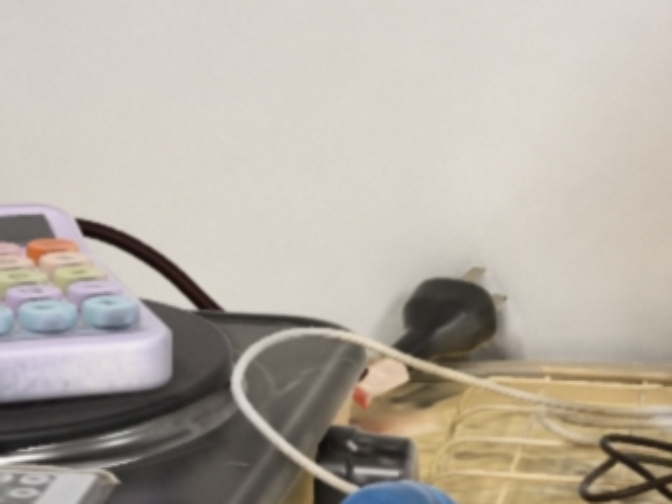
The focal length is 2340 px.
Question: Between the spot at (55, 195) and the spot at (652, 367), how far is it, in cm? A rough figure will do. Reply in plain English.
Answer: The 3D distance between the spot at (652, 367) and the spot at (55, 195) comes to 25 centimeters.

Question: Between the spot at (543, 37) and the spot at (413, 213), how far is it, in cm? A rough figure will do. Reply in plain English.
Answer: The 3D distance between the spot at (413, 213) and the spot at (543, 37) comes to 9 centimeters.

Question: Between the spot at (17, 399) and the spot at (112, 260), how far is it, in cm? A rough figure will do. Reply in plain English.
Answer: The 3D distance between the spot at (112, 260) and the spot at (17, 399) comes to 28 centimeters.

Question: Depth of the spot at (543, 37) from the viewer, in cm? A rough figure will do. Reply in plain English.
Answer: The scene depth at the spot at (543, 37) is 90 centimeters.

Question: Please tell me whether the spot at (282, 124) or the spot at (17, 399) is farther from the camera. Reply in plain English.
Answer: Of the pair the spot at (282, 124) and the spot at (17, 399), the one farther out is the spot at (282, 124).

